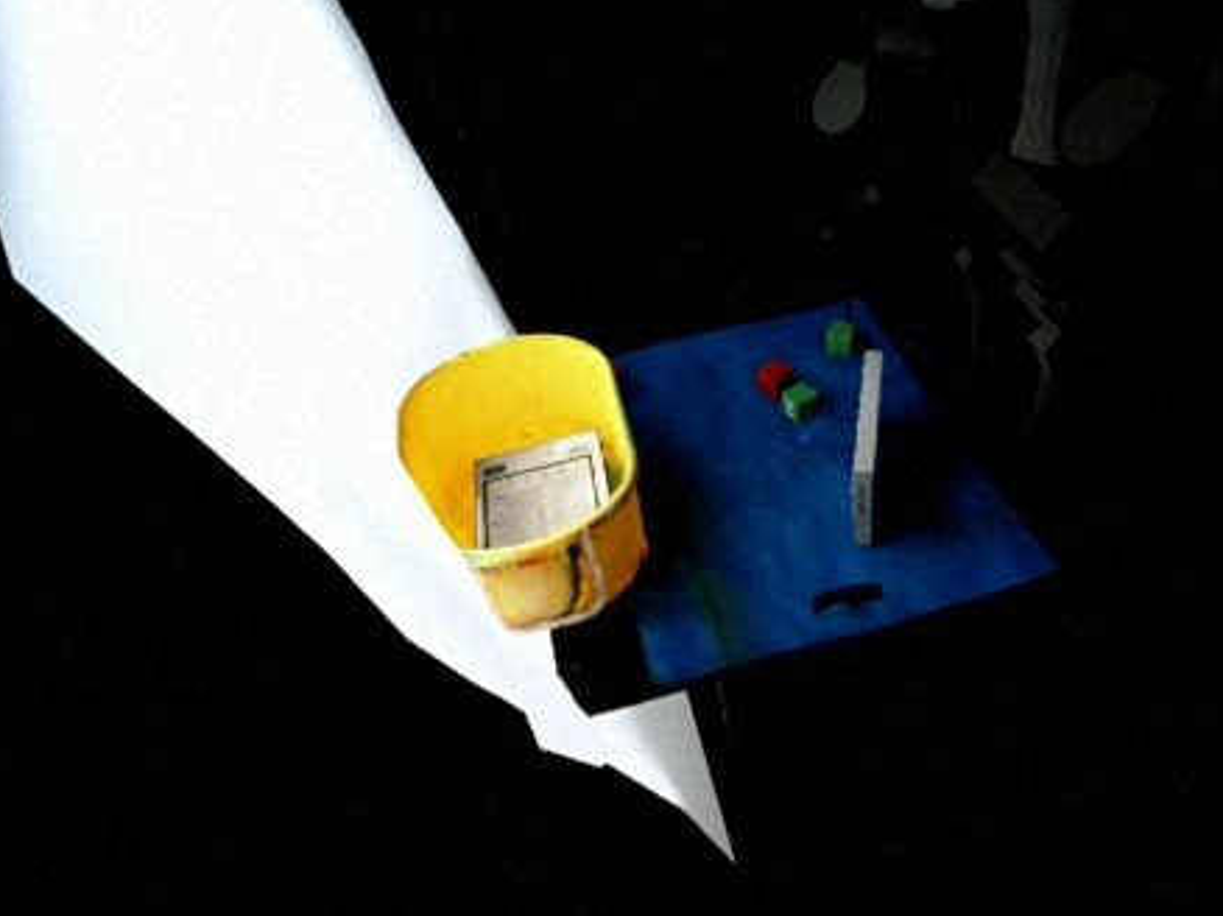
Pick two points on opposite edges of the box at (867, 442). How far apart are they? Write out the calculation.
Physical size: about 19.7 cm
Edges: (860, 544), (875, 352)
Apparent size = sqrt((875 - 860)^2 + (544 - 352)^2) = 193 px
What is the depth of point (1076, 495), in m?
1.71
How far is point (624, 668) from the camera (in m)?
0.80
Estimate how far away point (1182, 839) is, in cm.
115.4
